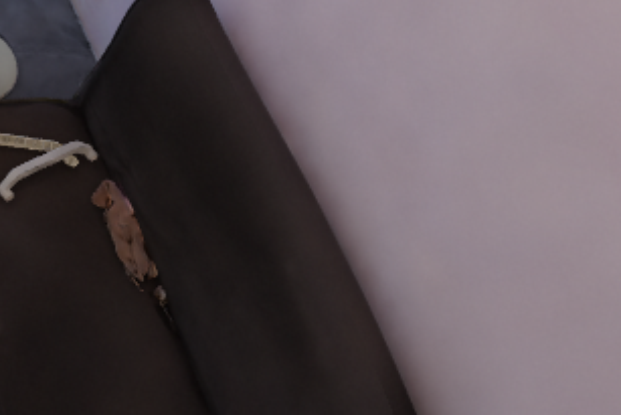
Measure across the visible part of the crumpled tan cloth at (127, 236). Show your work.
Physical size ≈ 28.4 cm
Opposite edges: (103, 184), (145, 275)
Size in the image = √((145 − 103)² + (275 − 184)²) = 100 px
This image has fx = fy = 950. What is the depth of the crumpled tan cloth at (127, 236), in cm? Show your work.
Distance = focal length × physical size / size in the image = 950 × 28.4 / 100 = 269.8 cm
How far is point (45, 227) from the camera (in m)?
2.491
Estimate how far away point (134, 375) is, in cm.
241.6
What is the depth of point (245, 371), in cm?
229.3
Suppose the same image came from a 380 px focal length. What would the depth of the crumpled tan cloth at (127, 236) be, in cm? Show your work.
Distance = focal length × physical size / size in the image = 380 × 28.4 / 100 = 107.9 cm
